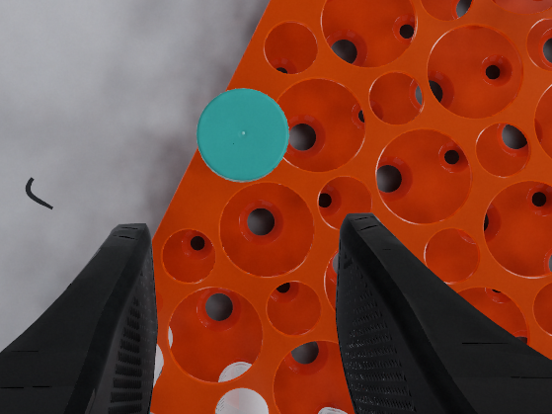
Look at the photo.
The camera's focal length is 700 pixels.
Query: Say how far the surface at column 256, row 229 is from the surface at column 511, row 351. Round it.
Result: About 20 centimetres apart.
Query: The surface at column 511, row 228 closer than 70 centimetres to the lens? Write 1 for yes and 0 for no.
Result: 1
Query: How much farther than the surface at column 407, row 324 is the surface at column 256, row 229 from the camera? Round it.
Result: The surface at column 256, row 229 is 19 centimetres farther back.
Query: Of the surface at column 34, row 293 and the surface at column 511, row 351, which is a longer way from the camera?
Result: I'd go with the surface at column 34, row 293.
